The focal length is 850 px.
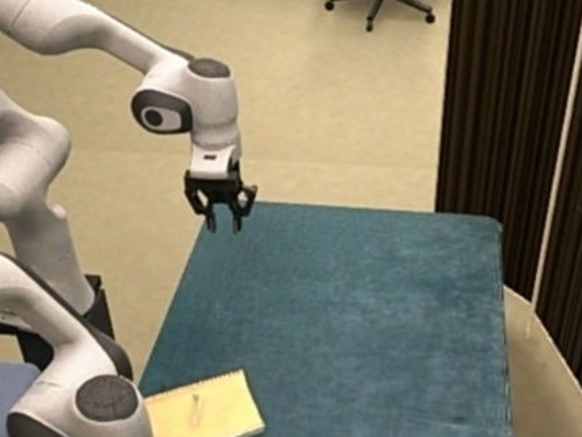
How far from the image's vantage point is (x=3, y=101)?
5.133 ft

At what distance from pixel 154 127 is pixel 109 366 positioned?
1.623 ft

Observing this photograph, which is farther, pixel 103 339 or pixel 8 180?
pixel 8 180

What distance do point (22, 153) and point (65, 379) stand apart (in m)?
0.617

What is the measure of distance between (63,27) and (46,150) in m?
0.279

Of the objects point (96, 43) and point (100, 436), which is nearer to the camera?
point (100, 436)

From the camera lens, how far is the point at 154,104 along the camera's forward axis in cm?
145.6

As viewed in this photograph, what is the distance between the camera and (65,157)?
1675mm

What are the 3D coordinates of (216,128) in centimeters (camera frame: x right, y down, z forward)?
(-12.6, -15.3, 148.1)

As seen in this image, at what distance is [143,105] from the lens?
4.801 ft

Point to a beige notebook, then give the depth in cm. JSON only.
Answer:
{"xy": [227, 416], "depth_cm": 157.5}

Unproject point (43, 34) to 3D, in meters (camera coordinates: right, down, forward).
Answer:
(-0.394, -0.295, 1.418)

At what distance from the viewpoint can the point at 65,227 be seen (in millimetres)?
1703

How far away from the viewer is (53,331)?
3.675 ft

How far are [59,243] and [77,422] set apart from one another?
736 mm

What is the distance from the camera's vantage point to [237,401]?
1.603 meters

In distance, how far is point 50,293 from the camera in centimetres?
110.5
